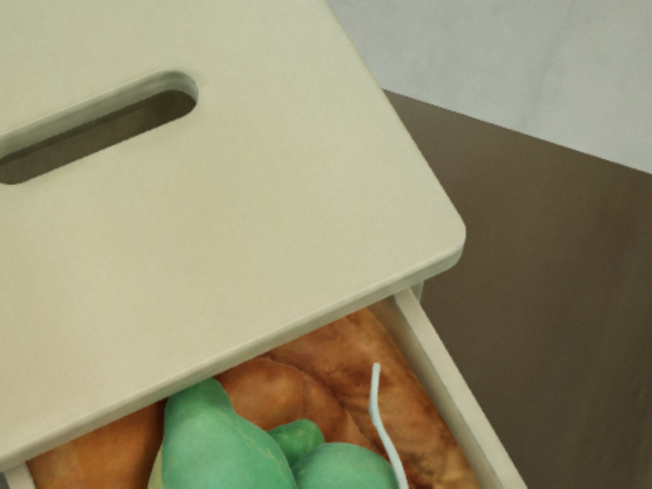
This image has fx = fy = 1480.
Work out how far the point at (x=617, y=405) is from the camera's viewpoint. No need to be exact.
47 centimetres
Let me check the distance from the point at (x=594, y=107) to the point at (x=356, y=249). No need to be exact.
103 centimetres
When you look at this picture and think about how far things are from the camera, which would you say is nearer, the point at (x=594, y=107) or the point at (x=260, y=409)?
the point at (x=260, y=409)
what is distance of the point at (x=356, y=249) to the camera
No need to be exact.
37 centimetres
